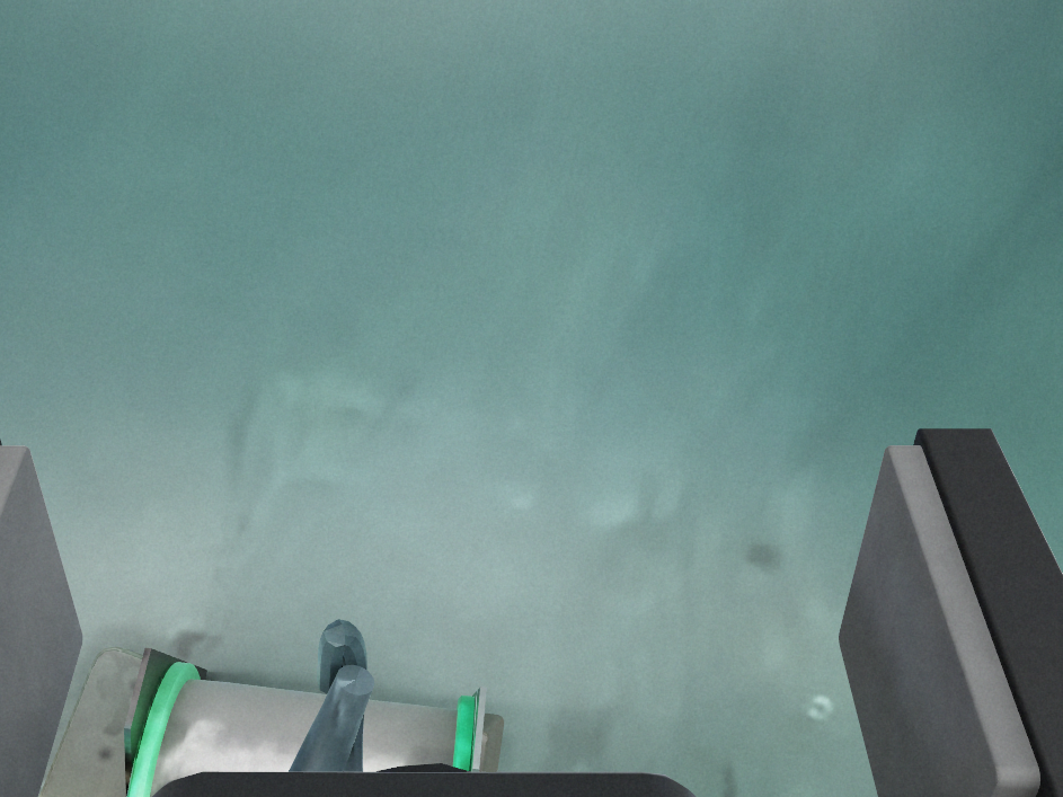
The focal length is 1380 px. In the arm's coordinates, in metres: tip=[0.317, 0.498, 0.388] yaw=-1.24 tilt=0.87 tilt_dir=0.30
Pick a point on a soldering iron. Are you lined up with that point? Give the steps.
Soldering iron: pixel (326, 741)
Going straight down, the gripper lands at: (439, 626)
Offset right in the image ≈ -0.023 m
Offset up in the image ≈ -0.026 m
Image right, in the arm's axes = (cos(yaw), sin(yaw)) = (cos(-1.24), sin(-1.24)) = (0.325, -0.946)
Image up, in the arm's axes = (-sin(yaw), cos(yaw)) = (0.946, 0.325)
Move = offset right * image right + offset up * image up = -0.023 * (0.325, -0.946) + (-0.026) * (0.946, 0.325) = (-0.032, 0.013) m
Goal = tip + move = (0.317, 0.498) + (-0.032, 0.013) = (0.285, 0.511) m
Length of the move = sqrt((-0.032)^2 + 0.013^2) = 0.035 m
Lined up (within 0.02 m)? 0.035 >= 0.02, so no
